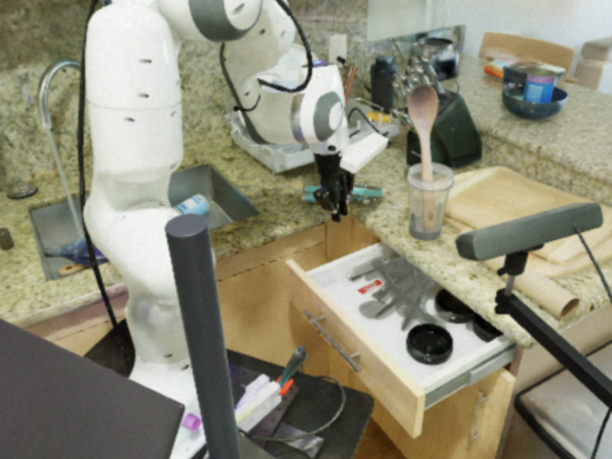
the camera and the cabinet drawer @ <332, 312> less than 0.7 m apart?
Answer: no
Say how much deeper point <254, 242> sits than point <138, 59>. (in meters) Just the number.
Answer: 0.662
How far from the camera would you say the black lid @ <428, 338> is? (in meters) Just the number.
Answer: 1.110
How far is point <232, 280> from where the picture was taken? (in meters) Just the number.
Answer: 1.306
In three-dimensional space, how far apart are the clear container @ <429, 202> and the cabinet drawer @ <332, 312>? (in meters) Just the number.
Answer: 0.318
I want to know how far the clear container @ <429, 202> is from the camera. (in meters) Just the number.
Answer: 1.136
